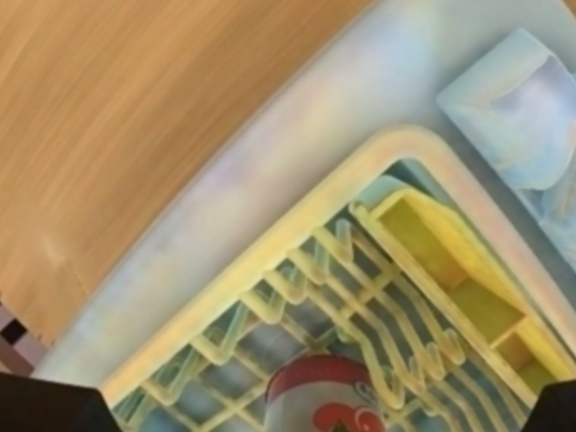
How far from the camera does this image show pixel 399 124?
0.106 metres

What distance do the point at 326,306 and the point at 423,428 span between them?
8.5 cm

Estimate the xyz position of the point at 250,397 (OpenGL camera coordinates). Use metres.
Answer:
(-0.017, -0.079, -0.189)

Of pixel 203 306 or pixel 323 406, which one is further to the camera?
pixel 323 406

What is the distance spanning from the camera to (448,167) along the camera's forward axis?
102 millimetres

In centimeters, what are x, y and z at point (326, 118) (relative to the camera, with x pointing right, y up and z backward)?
(0.9, 2.3, -10.7)

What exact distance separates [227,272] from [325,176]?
35mm

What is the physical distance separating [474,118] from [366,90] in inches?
1.04

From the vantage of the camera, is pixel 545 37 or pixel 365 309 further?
pixel 365 309

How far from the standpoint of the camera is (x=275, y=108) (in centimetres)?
10.8

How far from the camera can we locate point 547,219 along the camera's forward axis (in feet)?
0.341

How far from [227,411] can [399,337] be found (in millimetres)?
83

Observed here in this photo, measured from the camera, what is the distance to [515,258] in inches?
4.24

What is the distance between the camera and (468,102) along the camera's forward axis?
93 mm

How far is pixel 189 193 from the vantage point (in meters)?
0.116

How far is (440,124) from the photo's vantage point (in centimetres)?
10.5

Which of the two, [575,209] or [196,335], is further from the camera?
[196,335]

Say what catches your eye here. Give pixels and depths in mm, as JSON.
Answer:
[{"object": "yellow dish rack", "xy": [457, 270], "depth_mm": 152}]
